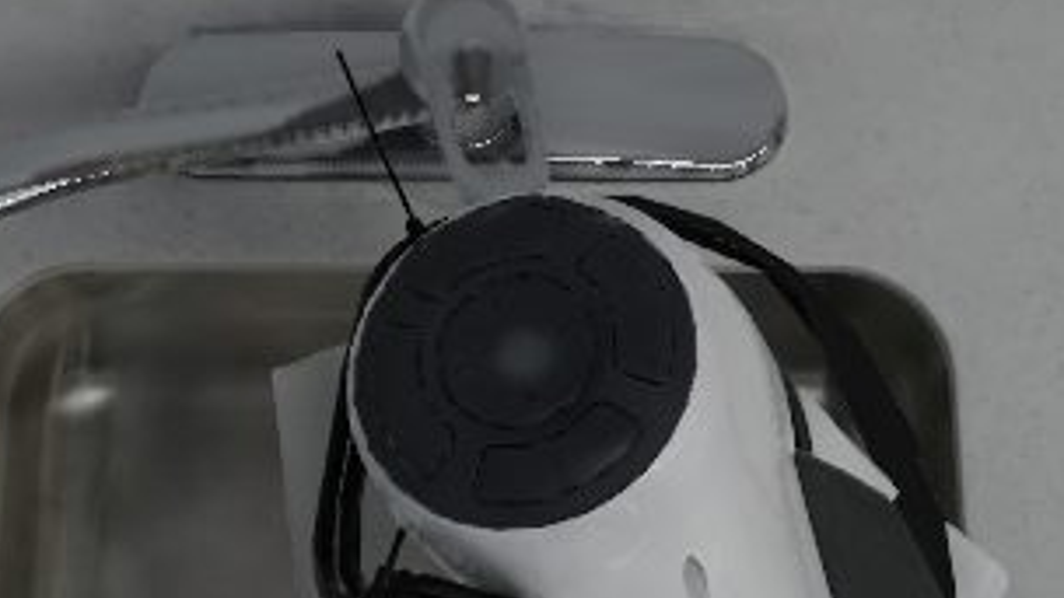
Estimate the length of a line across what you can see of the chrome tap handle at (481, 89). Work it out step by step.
Real size ≈ 4.0 cm
Opposite edges: (424, 99), (534, 80)
Apparent size = √((534 − 424)² + (99 − 80)²) = 112 px
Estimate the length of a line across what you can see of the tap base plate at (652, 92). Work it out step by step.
Real size ≈ 5.9 cm
Opposite edges: (658, 35), (658, 181)
Apparent size = 181 − 35 = 146 px
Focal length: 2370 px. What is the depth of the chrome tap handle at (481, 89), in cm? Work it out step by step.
Distance = focal length × real size / apparent size = 2370 × 4.0 / 112 = 84.6 cm
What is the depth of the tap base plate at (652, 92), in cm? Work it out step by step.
Distance = focal length × real size / apparent size = 2370 × 5.9 / 146 = 95.8 cm
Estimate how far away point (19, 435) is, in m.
1.029
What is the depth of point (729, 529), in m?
0.447
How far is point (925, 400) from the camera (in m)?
1.010
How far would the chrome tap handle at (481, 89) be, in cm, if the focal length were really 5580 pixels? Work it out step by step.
Distance = focal length × real size / apparent size = 5580 × 4.0 / 112 = 199.3 cm
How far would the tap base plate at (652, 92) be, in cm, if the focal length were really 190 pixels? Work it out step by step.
Distance = focal length × real size / apparent size = 190 × 5.9 / 146 = 7.7 cm
